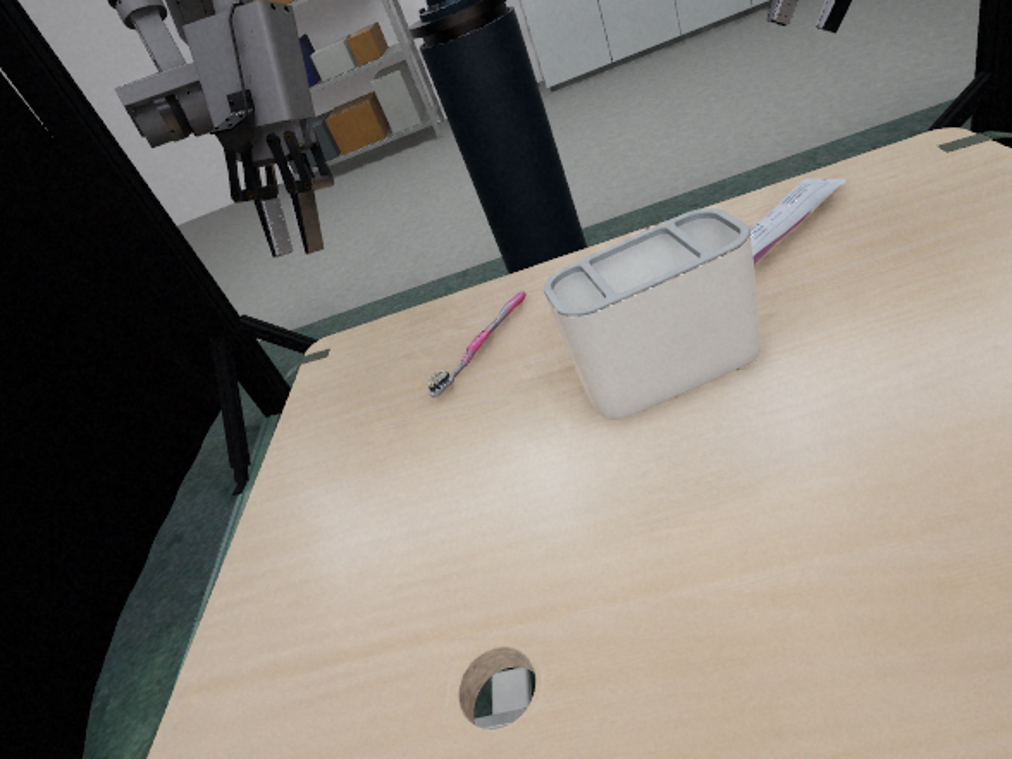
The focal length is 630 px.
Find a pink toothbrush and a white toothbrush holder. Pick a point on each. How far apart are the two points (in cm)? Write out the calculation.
Pink toothbrush: at (443, 379), depth ≈ 63.3 cm
White toothbrush holder: at (670, 290), depth ≈ 45.3 cm
Offset in the image plane ≈ 19.0 cm
Depth offset = 63.3 - 45.3 = 18.0 cm
Distance = sqrt(offset in the image plane^2 + depth offset^2) = sqrt(19.0^2 + 18.0^2) = 26.2 cm
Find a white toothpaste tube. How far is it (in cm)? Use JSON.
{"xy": [794, 203], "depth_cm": 63.1}
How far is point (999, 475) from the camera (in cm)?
36.8
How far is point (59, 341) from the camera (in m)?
1.63
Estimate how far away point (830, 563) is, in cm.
36.3
